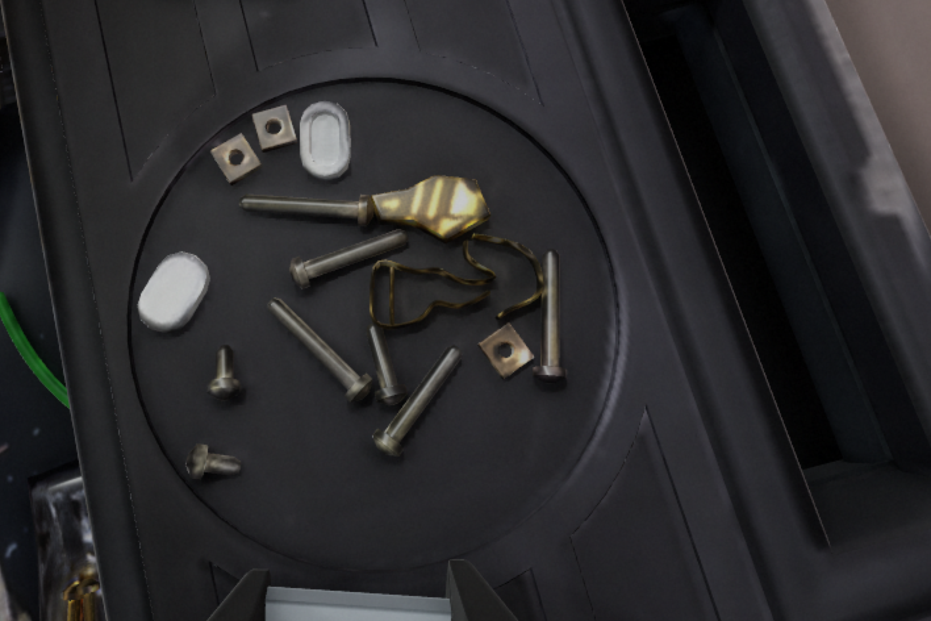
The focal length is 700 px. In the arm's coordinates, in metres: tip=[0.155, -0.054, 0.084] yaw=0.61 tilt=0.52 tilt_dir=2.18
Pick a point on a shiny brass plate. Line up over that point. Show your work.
Shiny brass plate: at (446, 213)
Spot straight below the gripper: (358, 580)
Error right in the picture: about 0.016 m
Error up in the picture: about 0.062 m
Picture right, in the arm's axes = (cos(yaw), sin(yaw)) = (cos(0.61), sin(0.61)) = (0.820, 0.573)
Picture up, in the arm's axes = (-sin(yaw), cos(yaw)) = (-0.573, 0.820)
Move = error right * picture right + error up * picture up = 0.016 * (0.820, 0.573) + 0.062 * (-0.573, 0.820) = (-0.022, 0.060) m
New position = tip + move = (0.155, -0.054) + (-0.022, 0.060) = (0.133, 0.006) m
Length of the move = sqrt((-0.022)^2 + 0.060^2) = 0.064 m
Already lined up (within 0.02 m)? 0.064 >= 0.02, so no
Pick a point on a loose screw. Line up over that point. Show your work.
Loose screw: at (551, 321)
Spot straight below the gripper: (358, 580)
Error right in the picture: about 0.034 m
Error up in the picture: about 0.043 m
Picture right, in the arm's axes = (cos(yaw), sin(yaw)) = (cos(0.61), sin(0.61)) = (0.820, 0.573)
Picture up, in the arm's axes = (-sin(yaw), cos(yaw)) = (-0.573, 0.820)
Move = error right * picture right + error up * picture up = 0.034 * (0.820, 0.573) + 0.043 * (-0.573, 0.820) = (0.003, 0.055) m
New position = tip + move = (0.155, -0.054) + (0.003, 0.055) = (0.158, 0.001) m
Length of the move = sqrt(0.003^2 + 0.055^2) = 0.055 m
Already lined up (within 0.02 m)? 0.055 >= 0.02, so no
